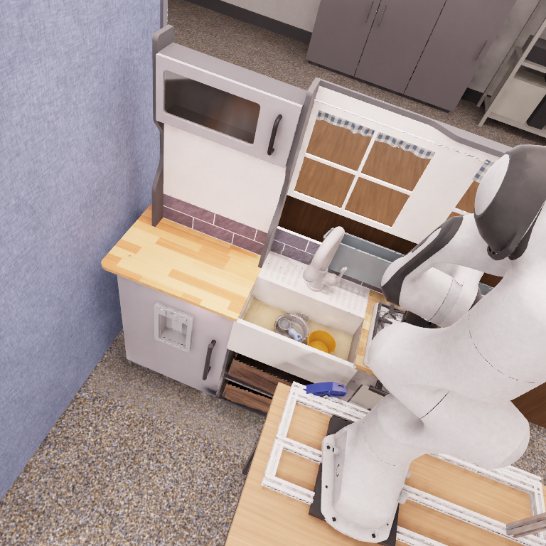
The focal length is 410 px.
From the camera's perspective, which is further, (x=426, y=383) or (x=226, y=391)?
(x=226, y=391)

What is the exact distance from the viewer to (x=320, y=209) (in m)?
1.265

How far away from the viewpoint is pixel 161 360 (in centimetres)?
137.0

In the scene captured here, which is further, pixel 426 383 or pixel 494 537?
pixel 494 537

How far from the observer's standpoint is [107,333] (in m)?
1.410

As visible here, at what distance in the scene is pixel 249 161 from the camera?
3.318 ft

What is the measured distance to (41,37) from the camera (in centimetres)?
67.3

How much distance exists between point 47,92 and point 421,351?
75.7 centimetres

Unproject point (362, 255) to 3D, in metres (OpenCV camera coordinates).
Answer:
(0.238, -0.046, 1.102)

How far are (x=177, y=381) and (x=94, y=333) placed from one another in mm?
341

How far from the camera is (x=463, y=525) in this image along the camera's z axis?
857 mm

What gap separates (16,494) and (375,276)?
1180 millimetres

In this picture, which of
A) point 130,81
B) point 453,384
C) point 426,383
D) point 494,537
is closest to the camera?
point 453,384

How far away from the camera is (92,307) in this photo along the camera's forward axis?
4.005 feet

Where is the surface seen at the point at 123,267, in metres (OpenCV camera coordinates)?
(-0.396, -0.014, 1.096)

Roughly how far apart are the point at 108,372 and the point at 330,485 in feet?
3.067

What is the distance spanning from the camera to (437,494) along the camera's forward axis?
0.886 meters
